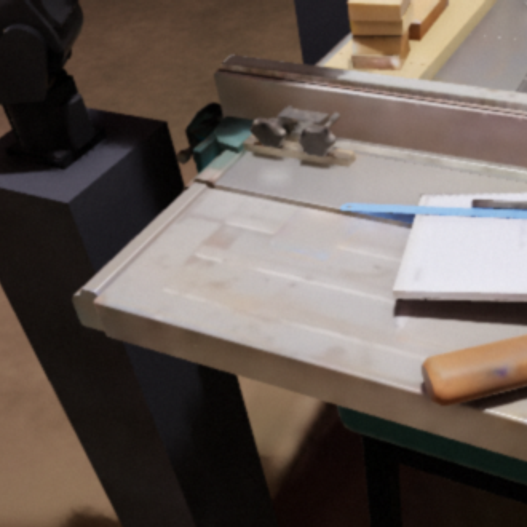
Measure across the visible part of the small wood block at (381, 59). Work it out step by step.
True size ≈ 5.8 cm
Opposite edges: (352, 68), (410, 51)
Size in pixels = √((410 − 352)² + (68 − 51)²) = 60 px
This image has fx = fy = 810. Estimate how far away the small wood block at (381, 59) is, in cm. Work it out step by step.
Distance from the camera = focal length × true size ÷ size in pixels = 810 × 5.8 ÷ 60 = 78.3 cm
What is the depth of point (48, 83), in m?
0.665
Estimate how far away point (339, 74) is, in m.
0.681
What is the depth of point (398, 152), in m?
0.676
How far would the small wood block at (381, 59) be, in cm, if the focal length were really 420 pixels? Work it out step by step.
Distance from the camera = focal length × true size ÷ size in pixels = 420 × 5.8 ÷ 60 = 40.6 cm
